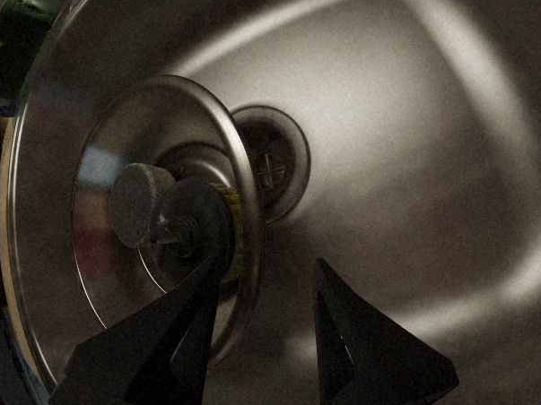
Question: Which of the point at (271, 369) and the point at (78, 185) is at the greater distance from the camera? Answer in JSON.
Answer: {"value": "point at (78, 185)"}

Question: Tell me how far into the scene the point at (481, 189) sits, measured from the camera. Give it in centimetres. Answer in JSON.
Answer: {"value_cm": 13.8}

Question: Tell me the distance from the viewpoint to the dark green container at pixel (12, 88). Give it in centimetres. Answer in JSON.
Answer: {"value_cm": 18.1}

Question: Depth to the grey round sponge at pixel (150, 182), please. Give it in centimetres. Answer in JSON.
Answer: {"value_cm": 20.5}

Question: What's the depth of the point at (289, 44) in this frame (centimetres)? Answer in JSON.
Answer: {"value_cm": 20.4}

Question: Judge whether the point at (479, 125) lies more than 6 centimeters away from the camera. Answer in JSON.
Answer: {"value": true}

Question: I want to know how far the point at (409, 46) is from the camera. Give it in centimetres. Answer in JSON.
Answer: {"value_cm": 15.9}

